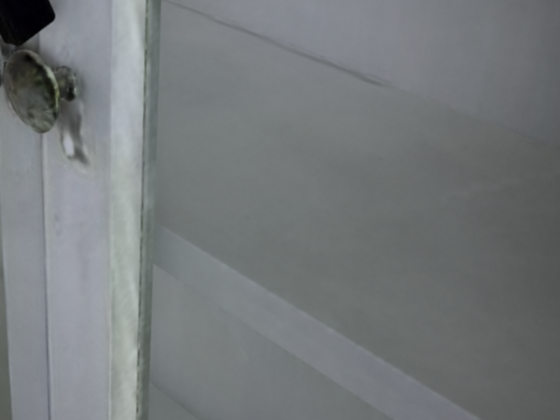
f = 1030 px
distance camera point (46, 243)
Report lengths in centimetres. A rough figure will do. Tell me briefly.
About 50 cm.
Find the distance between point (4, 220) and point (121, 367). Report lengths in centimetres. A rough figure will do. Tell me briefly.
11 cm
Can you tell how far point (71, 206) is from the camera, in centimetres? A rough figure will do. Tell me briefly.
48 cm, roughly.
